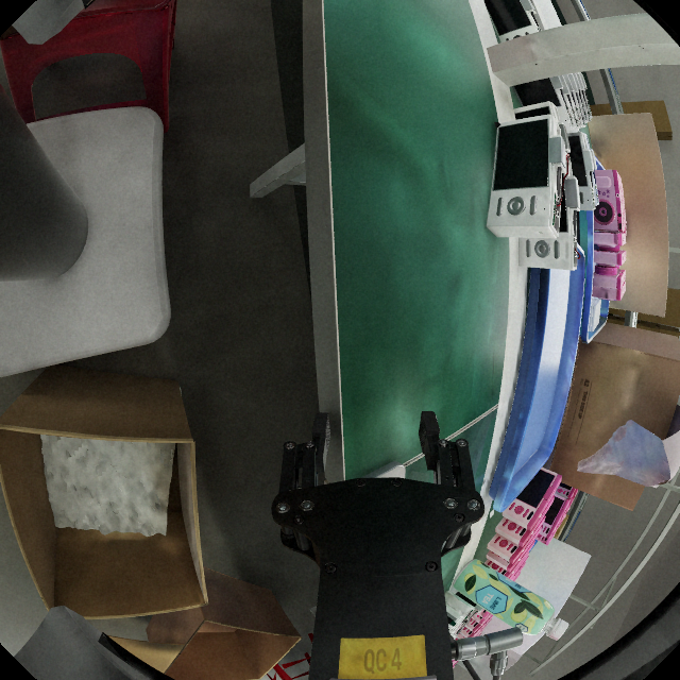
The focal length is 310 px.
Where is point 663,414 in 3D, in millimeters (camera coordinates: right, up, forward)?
(590, -137, 341)

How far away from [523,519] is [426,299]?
478mm

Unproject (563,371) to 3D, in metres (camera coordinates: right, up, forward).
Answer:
(0.387, -0.054, 0.446)

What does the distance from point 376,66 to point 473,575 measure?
61.4cm

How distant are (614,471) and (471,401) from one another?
423mm

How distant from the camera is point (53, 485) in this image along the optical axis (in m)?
0.492

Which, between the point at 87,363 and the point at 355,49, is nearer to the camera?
the point at 355,49

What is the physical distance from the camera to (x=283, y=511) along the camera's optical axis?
0.115 m

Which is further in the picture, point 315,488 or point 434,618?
point 315,488

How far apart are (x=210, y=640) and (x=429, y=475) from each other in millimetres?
1612

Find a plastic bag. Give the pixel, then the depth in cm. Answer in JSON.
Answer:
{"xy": [658, 463], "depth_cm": 24.6}

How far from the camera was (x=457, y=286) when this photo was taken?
0.220 metres

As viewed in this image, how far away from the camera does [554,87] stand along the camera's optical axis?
0.224 meters

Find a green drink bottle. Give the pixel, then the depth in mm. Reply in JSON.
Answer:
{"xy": [493, 595], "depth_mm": 321}

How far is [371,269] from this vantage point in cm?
17.1

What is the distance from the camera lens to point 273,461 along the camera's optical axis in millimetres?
1010

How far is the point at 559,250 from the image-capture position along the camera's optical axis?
0.235 metres

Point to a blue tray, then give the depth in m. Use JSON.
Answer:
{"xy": [523, 428], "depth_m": 0.298}

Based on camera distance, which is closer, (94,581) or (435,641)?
(435,641)

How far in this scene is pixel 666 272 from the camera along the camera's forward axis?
0.421 m
